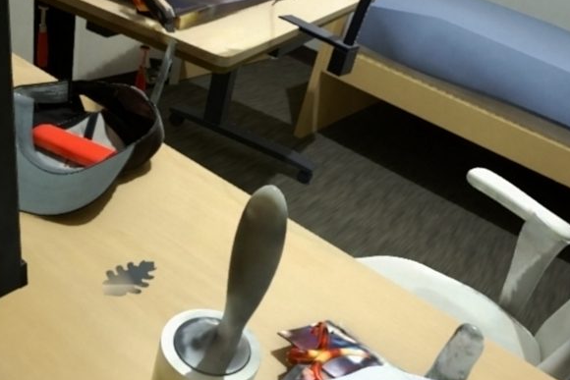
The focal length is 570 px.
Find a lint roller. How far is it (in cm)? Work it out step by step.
Location: (201, 366)
Opposite edges: (173, 317), (257, 338)
Apparent size = sqrt((257 - 173)^2 + (338 - 317)^2) = 87 px
True size: about 5.8 cm
Distance = focal length * true size / apparent size = 570 * 5.8 / 87 = 38.0 cm
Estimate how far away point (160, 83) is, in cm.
114.6
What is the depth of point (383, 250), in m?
2.101
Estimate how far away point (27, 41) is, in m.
2.109
